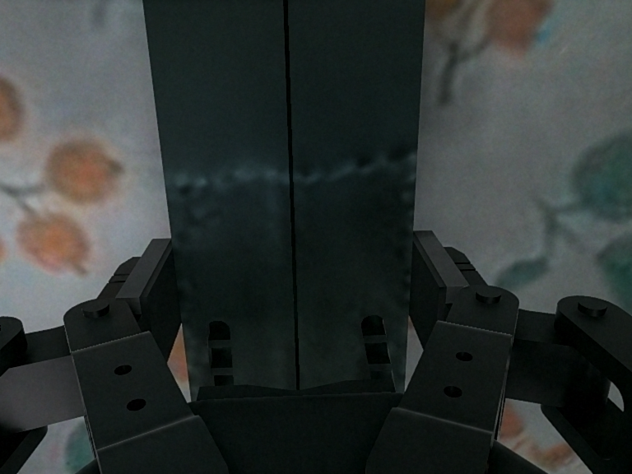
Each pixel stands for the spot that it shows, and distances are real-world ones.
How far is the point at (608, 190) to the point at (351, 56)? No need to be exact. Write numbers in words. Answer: eleven centimetres
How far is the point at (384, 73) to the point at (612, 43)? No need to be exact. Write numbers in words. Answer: eight centimetres
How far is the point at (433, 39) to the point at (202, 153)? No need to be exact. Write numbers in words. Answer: eight centimetres
